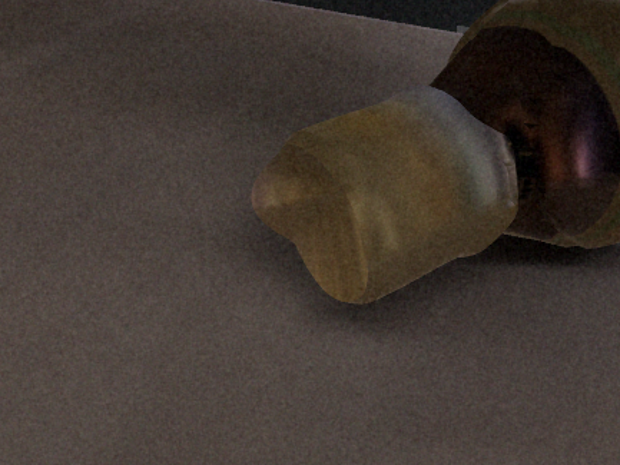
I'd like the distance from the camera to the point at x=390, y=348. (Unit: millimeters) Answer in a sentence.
In this image, the depth of the point at x=390, y=348 is roughly 102 mm.

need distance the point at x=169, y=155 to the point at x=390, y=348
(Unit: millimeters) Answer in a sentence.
The direct distance between the point at x=169, y=155 and the point at x=390, y=348 works out to 86 mm.

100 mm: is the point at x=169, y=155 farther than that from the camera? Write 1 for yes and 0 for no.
1

